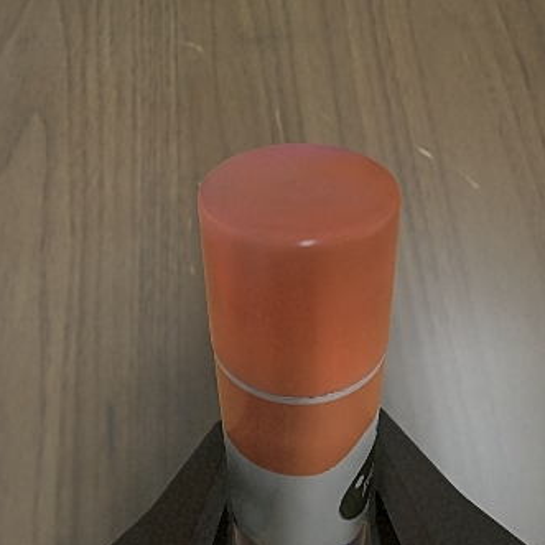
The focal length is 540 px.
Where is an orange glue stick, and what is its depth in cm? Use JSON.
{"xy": [280, 483], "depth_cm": 8.3}
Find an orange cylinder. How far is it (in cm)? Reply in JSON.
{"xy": [298, 241], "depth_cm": 6.0}
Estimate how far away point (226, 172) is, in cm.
7.3
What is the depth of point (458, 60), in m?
0.19
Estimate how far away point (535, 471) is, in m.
0.15
